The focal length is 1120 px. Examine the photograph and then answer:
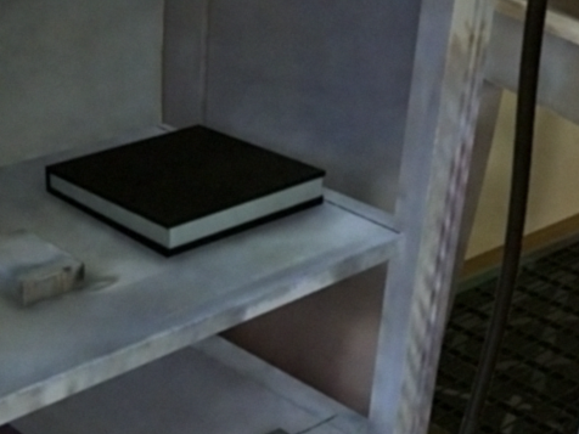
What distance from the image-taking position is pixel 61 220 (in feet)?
2.709

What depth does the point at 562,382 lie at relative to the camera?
131.7cm

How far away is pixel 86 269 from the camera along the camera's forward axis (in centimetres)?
75.6

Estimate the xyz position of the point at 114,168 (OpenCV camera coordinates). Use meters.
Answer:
(-0.134, -0.038, 0.862)

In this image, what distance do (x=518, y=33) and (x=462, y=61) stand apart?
0.274 m

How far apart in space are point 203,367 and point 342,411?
13.1 cm

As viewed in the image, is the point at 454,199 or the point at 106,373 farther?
the point at 454,199

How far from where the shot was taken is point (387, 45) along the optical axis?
854 millimetres

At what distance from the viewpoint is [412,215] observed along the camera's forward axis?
0.838 m

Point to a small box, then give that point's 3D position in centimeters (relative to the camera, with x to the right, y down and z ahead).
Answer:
(18,269), at (-17.3, 3.3, 70.8)

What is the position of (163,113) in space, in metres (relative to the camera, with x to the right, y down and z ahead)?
(-0.116, -0.095, 1.037)

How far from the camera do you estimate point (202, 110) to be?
100.5cm

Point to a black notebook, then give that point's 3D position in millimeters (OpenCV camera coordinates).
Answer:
[236,195], at (-39, -16, 820)

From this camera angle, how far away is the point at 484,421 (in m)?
1.250

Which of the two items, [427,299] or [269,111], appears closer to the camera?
[427,299]

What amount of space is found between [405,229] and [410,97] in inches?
3.86

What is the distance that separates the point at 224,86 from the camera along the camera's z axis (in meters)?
0.982

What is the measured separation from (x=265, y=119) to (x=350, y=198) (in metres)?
0.111
